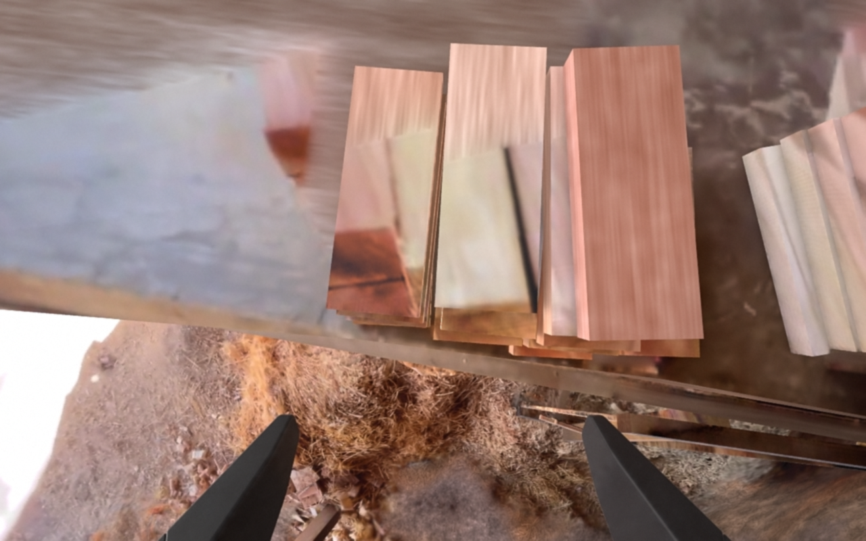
1. Required end-effector translation to the long wooden beam seen at [684, 426] in mm?
right by 237, down by 201, forward by 139
2. Point [849, 189], relative to the gripper: left side or right side?
right
3. Is the reddish plank seen at [633, 191] on the gripper's right or left side?
right
4. I need to center on point [528, 105]. Shift left or right?
right
5. How far does the hand need to go straight ahead to be even with point [528, 105] in mm? Number only.
214
